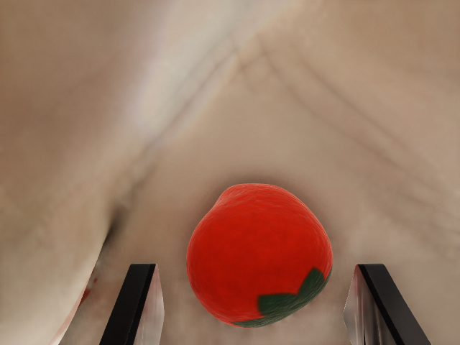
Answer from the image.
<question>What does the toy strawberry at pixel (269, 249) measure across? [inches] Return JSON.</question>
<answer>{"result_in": 1.5}</answer>
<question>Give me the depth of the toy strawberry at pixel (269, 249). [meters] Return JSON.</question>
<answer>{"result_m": 0.070}</answer>
